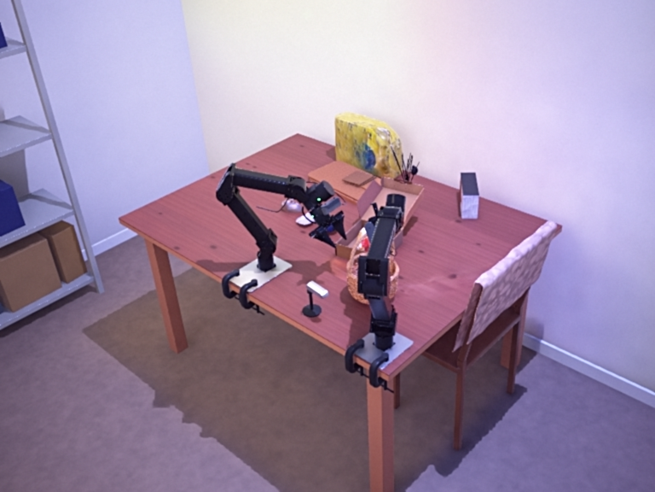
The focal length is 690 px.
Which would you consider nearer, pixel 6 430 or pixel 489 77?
pixel 489 77

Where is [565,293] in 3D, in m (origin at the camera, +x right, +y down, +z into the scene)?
(1.025, 0.204, 2.983)

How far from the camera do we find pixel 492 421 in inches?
113.82

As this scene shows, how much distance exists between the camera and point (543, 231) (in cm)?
244.7

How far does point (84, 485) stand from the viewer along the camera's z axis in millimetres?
2731

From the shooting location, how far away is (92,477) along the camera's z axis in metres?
2.760

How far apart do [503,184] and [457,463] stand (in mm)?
1166

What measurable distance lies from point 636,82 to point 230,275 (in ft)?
5.176

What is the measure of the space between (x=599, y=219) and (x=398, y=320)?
98.4 cm

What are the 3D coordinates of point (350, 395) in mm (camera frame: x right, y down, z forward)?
(100, 662, 3058)

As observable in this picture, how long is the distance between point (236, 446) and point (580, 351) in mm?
1553

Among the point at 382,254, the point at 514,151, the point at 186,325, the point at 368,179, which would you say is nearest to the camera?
the point at 382,254

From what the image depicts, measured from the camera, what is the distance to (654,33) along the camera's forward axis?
2.269 meters

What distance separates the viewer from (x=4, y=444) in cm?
293.0

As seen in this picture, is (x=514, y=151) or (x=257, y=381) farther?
(x=257, y=381)

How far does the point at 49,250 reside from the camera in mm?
3549

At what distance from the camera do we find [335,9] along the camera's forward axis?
10.448 ft

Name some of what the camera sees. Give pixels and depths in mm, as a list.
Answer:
- patterned cloth (498, 295): 2358 mm
